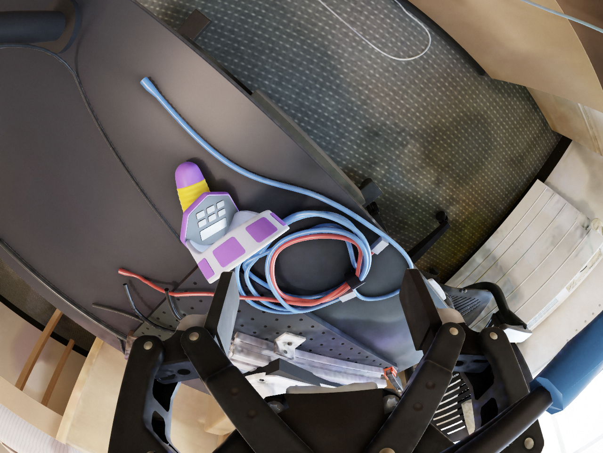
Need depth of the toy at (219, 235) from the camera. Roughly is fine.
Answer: 28cm
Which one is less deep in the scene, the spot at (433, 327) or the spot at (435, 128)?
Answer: The spot at (433, 327)
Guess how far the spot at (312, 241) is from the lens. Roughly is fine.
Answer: 32cm
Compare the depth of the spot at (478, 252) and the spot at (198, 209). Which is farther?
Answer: The spot at (478, 252)
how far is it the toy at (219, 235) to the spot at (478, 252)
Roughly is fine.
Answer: 122cm
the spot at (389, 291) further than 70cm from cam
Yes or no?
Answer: No
